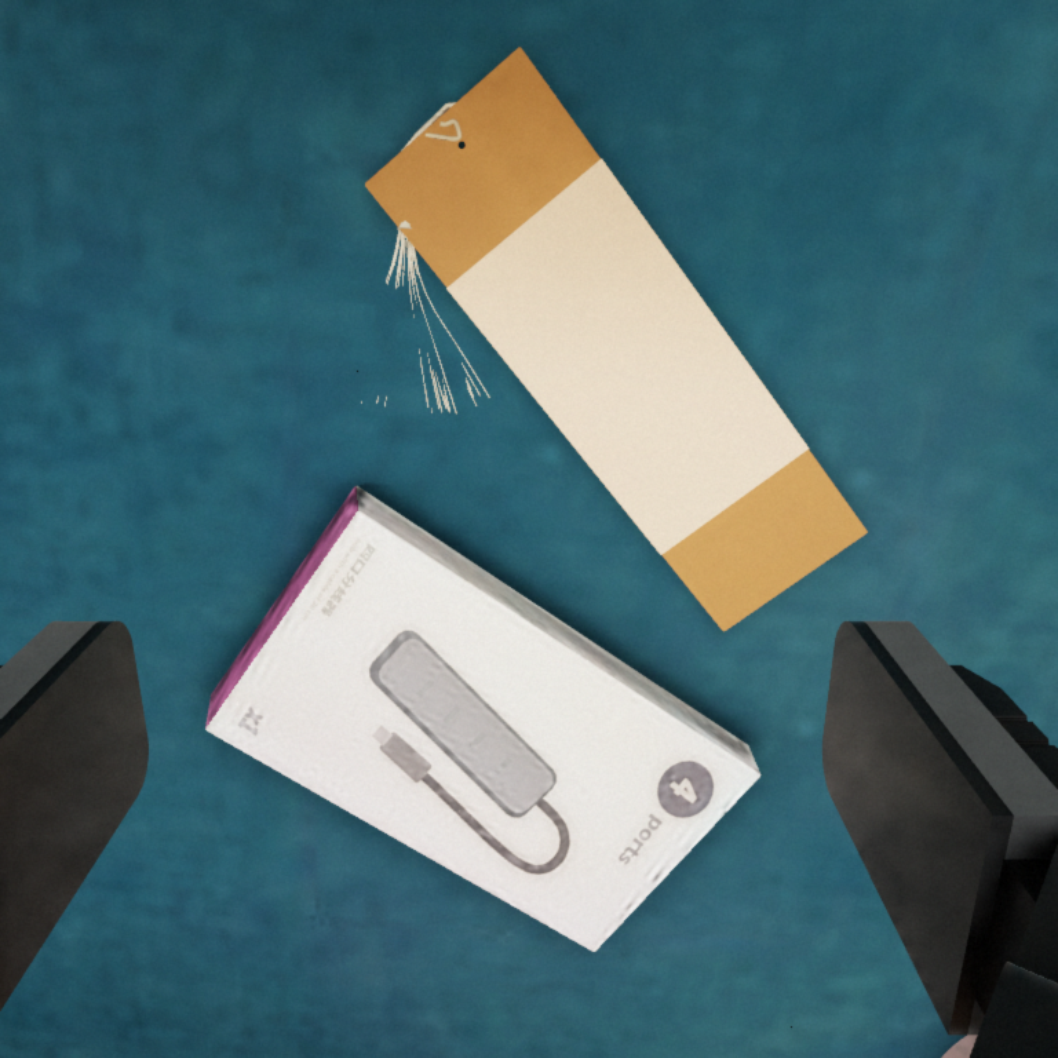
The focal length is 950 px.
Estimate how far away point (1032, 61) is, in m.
0.311
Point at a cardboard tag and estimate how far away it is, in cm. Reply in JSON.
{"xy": [606, 273], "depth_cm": 32.9}
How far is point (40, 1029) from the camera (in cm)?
44.4
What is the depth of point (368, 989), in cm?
43.8
